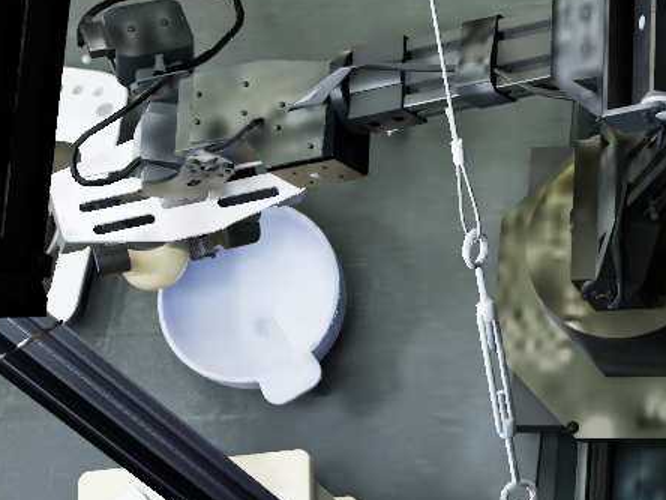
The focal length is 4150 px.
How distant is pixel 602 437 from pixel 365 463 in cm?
16.6

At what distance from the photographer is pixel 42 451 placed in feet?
8.842

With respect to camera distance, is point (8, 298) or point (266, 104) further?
point (266, 104)

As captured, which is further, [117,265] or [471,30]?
[117,265]

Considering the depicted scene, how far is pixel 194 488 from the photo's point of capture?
1.522m

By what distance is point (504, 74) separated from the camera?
7.243 feet

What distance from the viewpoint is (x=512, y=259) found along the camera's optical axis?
102.39 inches

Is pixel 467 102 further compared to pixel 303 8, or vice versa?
pixel 303 8

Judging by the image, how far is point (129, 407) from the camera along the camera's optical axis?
4.849 ft

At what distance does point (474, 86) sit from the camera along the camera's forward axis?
7.258 ft

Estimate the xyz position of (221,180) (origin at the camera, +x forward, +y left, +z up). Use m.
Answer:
(2.343, 0.063, 0.039)

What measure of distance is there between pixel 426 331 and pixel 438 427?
65 millimetres

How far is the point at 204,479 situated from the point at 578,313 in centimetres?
98.9

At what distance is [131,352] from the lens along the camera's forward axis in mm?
2699

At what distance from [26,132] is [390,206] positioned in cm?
140.5

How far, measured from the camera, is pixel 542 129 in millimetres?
2659

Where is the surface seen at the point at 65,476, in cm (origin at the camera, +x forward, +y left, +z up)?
(268.4, 17.3, -14.7)

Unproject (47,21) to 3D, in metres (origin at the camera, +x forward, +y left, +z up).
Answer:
(1.292, 0.089, 0.071)

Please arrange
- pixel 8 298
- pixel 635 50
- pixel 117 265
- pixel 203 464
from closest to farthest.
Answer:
pixel 8 298 < pixel 203 464 < pixel 635 50 < pixel 117 265

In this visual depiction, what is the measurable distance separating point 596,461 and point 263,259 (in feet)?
0.892

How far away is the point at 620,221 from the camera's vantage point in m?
2.386

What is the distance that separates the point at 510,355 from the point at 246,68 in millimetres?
359

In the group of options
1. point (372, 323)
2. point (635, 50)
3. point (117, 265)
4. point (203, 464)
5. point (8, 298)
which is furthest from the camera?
point (372, 323)
